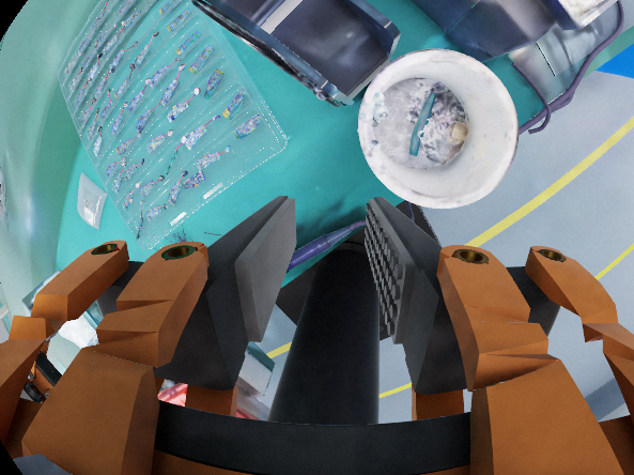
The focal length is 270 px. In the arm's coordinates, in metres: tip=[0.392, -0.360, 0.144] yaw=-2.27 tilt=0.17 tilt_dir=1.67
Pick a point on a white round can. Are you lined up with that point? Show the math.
White round can: at (462, 71)
Spot straight below the gripper: (350, 166)
Offset right in the picture: about 0.064 m
Offset up in the picture: about 0.073 m
Picture right, in the arm's axes = (cos(yaw), sin(yaw)) = (cos(-2.27), sin(-2.27)) = (-0.644, -0.765)
Picture up, in the arm's axes = (-sin(yaw), cos(yaw)) = (0.765, -0.644)
Move = offset right * picture right + offset up * picture up = 0.064 * (-0.644, -0.765) + 0.073 * (0.765, -0.644) = (0.015, -0.096) m
Target = tip + move = (0.392, -0.360) + (0.015, -0.096) = (0.407, -0.456) m
Length of the move = sqrt(0.015^2 + (-0.096)^2) = 0.097 m
Lined up (within 0.02 m)? 0.097 >= 0.02, so no
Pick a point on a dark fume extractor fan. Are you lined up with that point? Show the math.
Dark fume extractor fan: at (331, 45)
Spot straight below the gripper: (350, 166)
Offset right in the picture: about -0.003 m
Offset up in the picture: about 0.073 m
Picture right, in the arm's axes = (cos(yaw), sin(yaw)) = (cos(-2.27), sin(-2.27)) = (-0.644, -0.765)
Picture up, in the arm's axes = (-sin(yaw), cos(yaw)) = (0.765, -0.644)
Move = offset right * picture right + offset up * picture up = -0.003 * (-0.644, -0.765) + 0.073 * (0.765, -0.644) = (0.058, -0.045) m
Target = tip + move = (0.392, -0.360) + (0.058, -0.045) = (0.450, -0.405) m
Length of the move = sqrt(0.058^2 + (-0.045)^2) = 0.073 m
Lined up (within 0.02 m)? 0.073 >= 0.02, so no
